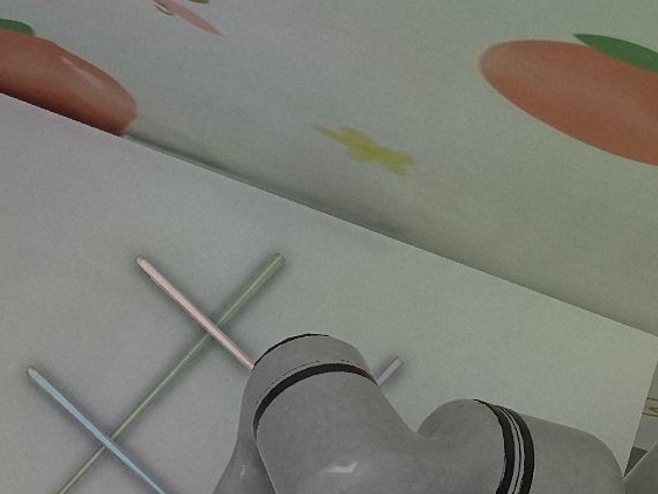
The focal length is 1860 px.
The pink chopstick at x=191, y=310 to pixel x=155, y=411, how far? ~0.07 m
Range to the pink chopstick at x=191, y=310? ~1.22 m
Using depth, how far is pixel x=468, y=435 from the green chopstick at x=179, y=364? ~0.47 m
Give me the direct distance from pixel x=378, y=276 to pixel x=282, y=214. ~0.08 m
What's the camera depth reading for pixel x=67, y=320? ~1.23 m
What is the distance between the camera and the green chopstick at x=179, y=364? ~1.22 m
